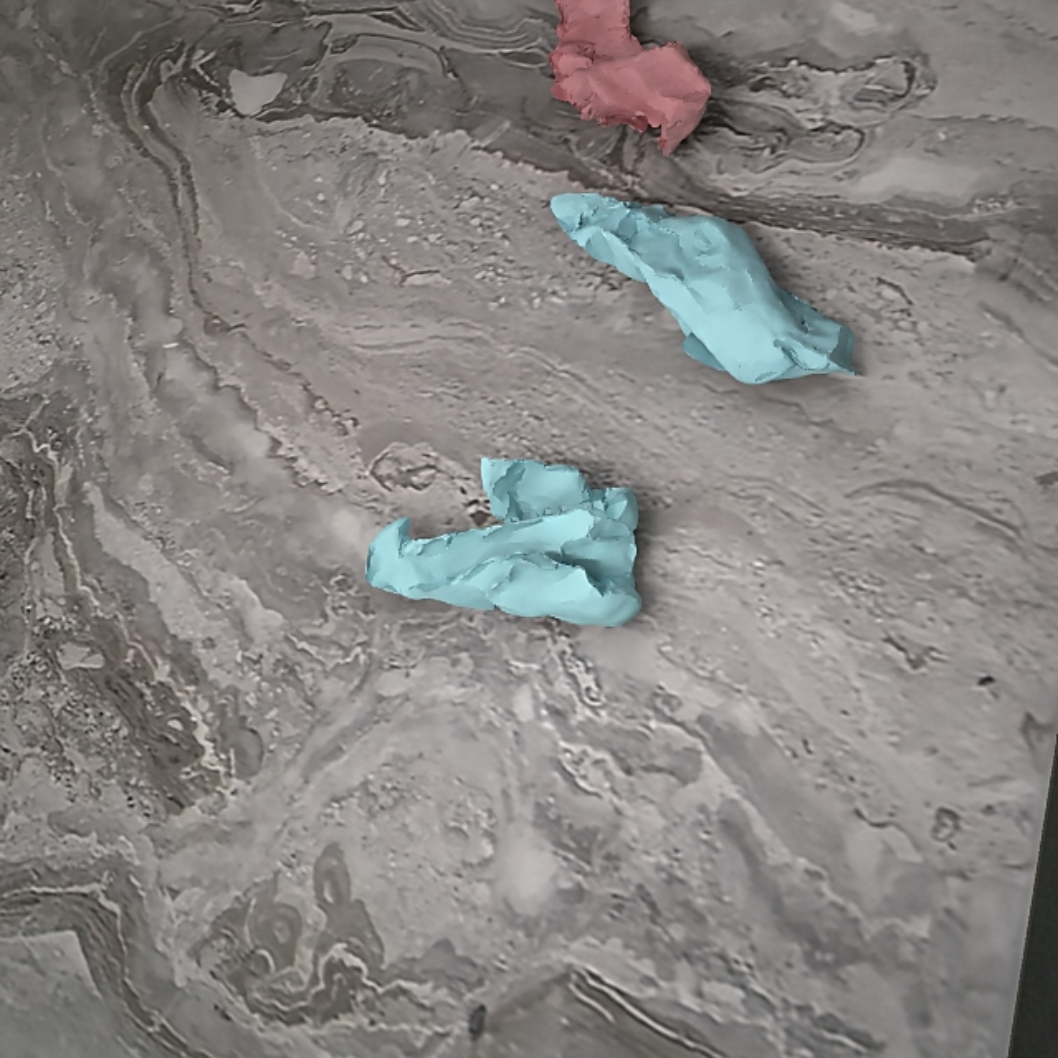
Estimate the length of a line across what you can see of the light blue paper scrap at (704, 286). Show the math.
Physical size ≈ 3.2 cm
Endpoints: (675, 318), (750, 238)
Apparent size = √((750 - 675)² + (318 - 238)²) = 110 px
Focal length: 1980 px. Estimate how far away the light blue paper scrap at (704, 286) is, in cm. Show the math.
Depth = focal length · physical size / apparent size = 1980 · 3.2 / 110 = 57.6 cm
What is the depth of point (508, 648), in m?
0.555
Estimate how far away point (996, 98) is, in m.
0.588
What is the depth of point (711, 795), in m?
0.523
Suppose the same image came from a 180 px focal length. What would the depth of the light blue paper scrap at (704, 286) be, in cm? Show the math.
Depth = focal length · physical size / apparent size = 180 · 3.2 / 110 = 5.2 cm
